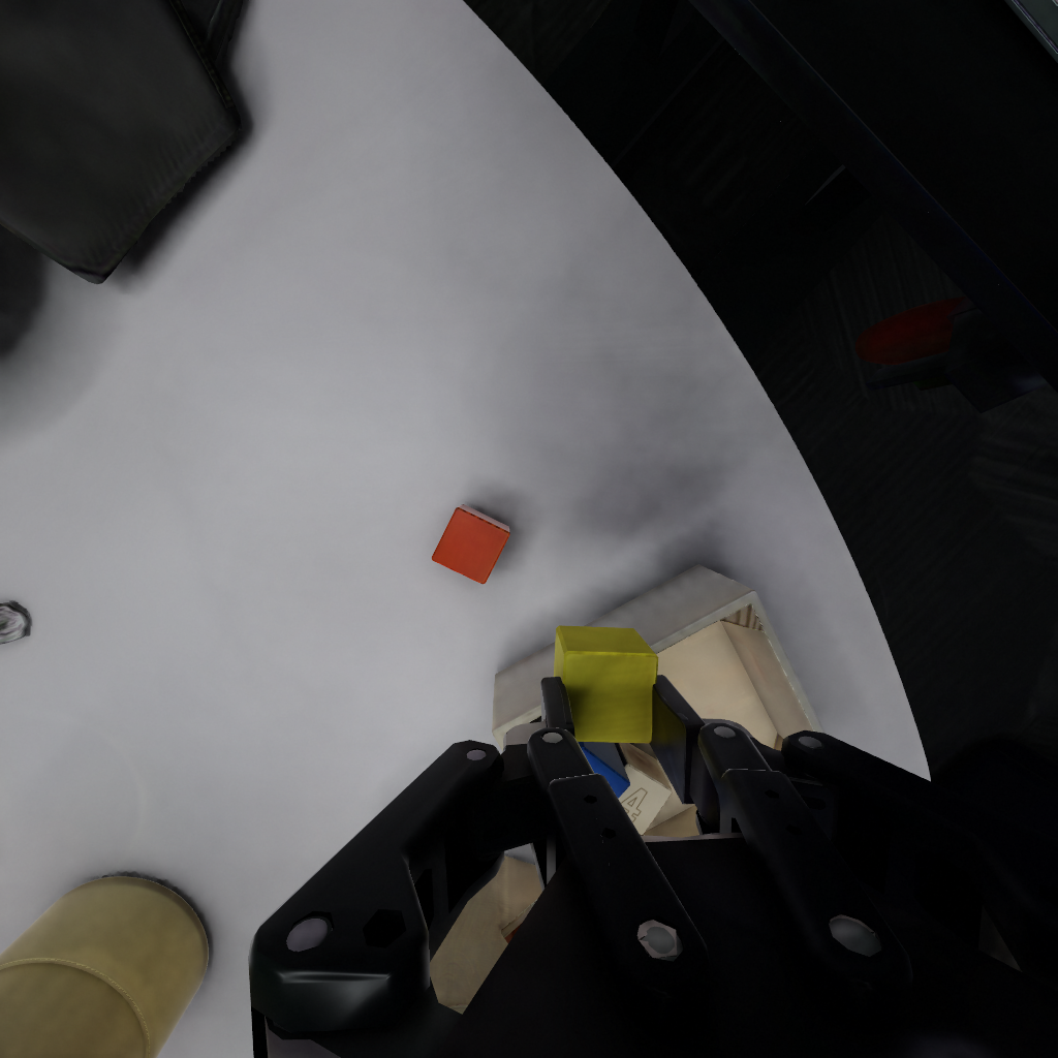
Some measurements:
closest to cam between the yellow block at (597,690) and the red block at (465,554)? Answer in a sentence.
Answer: The yellow block sits closer.
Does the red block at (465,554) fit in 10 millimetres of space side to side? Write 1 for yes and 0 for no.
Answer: 0
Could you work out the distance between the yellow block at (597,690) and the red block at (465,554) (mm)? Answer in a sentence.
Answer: They're about 105 millimetres apart.
